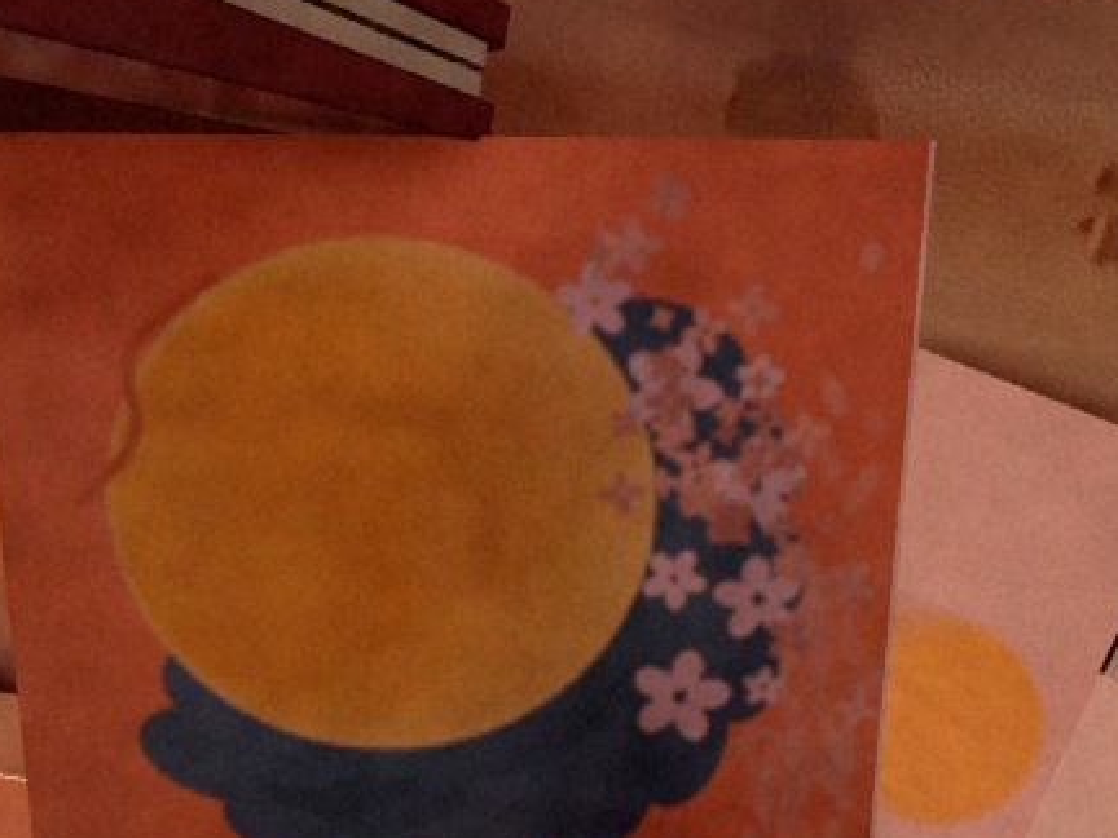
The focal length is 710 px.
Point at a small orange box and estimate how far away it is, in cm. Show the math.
Location: (288, 709)
Opposite edges: (2, 554), (900, 554)
Span in the image = 900 − 2 = 898 px
Real span ≈ 8.3 cm
Distance from the camera = focal length × real span ÷ span in the image = 710 × 8.3 ÷ 898 = 6.6 cm
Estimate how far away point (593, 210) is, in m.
0.061
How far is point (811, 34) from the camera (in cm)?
18.3
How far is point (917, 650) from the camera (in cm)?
18.8
